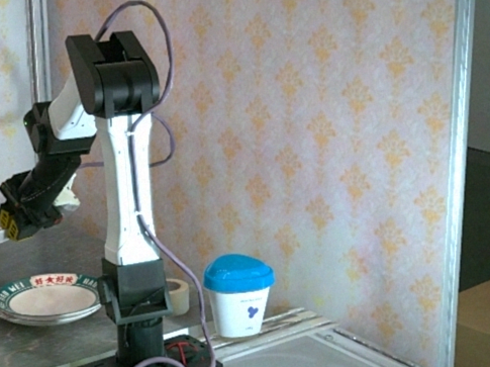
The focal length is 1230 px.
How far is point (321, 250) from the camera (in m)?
1.821
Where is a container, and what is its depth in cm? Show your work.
Position in the image: (243, 311)
Opposite edges: (213, 315), (263, 314)
Size in pixels = sqrt((263 - 213)^2 + (315 - 314)^2) = 50 px
Real size: about 7.2 cm
Distance = focal length * real size / size in pixels = 1230 * 7.2 / 50 = 177.1 cm
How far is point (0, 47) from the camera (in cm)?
232.3
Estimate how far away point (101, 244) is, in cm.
218.2
